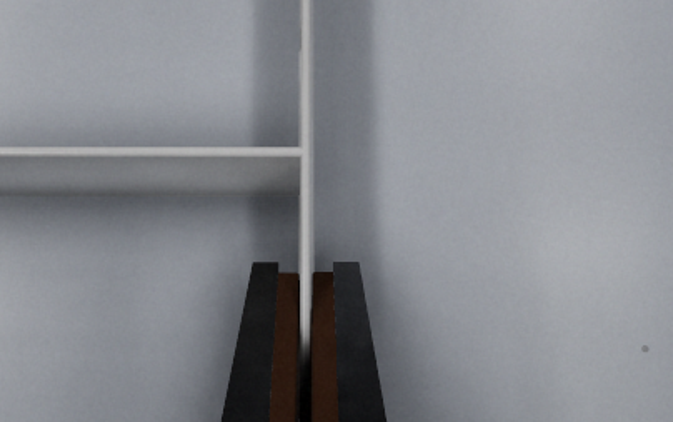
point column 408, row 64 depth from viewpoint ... 137 millimeters
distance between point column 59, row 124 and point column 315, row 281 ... 53 millimeters
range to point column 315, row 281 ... 113 millimeters
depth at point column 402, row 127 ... 135 millimeters
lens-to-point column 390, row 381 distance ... 127 millimeters
